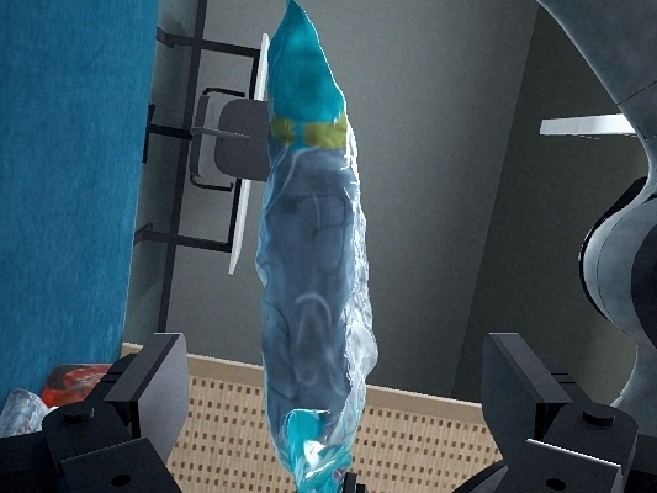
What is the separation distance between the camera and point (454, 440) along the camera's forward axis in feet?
3.748

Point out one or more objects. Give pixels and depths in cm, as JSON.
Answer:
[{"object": "snack bag", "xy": [322, 308], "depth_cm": 24.3}]

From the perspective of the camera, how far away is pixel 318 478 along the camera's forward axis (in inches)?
10.57

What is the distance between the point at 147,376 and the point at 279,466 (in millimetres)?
1076

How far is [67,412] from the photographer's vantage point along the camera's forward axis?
0.104 metres

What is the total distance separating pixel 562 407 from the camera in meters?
0.109

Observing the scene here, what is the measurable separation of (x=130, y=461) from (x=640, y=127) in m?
0.435

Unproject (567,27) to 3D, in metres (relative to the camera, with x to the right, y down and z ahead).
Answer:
(0.166, -0.152, 0.440)

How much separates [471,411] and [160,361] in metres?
1.073

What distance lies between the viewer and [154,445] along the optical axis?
124 millimetres

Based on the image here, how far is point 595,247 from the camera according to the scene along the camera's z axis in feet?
1.506

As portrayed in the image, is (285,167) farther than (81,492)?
Yes

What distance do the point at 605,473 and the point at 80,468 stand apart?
6.9cm

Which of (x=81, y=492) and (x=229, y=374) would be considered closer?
(x=81, y=492)

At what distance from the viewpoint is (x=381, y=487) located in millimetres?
1150

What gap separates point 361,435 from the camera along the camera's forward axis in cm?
113.1

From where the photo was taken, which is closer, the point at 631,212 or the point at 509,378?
the point at 509,378

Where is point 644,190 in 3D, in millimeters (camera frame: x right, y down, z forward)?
(227, -40, 456)
